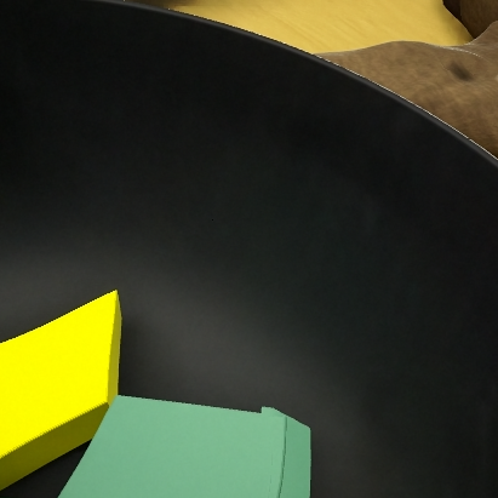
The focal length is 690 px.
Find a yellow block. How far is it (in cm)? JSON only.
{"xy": [57, 368], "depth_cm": 12.1}
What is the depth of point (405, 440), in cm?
12.0
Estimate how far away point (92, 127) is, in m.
0.134
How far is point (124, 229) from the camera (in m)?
0.141
